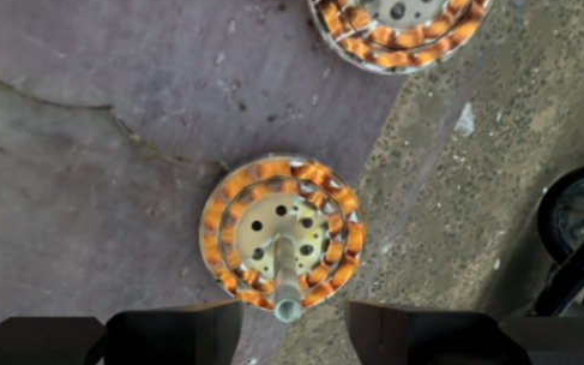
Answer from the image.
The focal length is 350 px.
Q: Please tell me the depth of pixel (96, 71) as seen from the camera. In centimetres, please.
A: The depth is 22.0 centimetres.
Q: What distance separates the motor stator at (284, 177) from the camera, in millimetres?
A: Estimated at 254 millimetres.
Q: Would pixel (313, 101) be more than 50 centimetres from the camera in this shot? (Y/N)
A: N
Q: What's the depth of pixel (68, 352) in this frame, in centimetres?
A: Maybe 8.9 centimetres.
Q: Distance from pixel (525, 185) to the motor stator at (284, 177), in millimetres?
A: The distance is about 1913 millimetres.
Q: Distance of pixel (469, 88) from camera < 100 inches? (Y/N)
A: Y
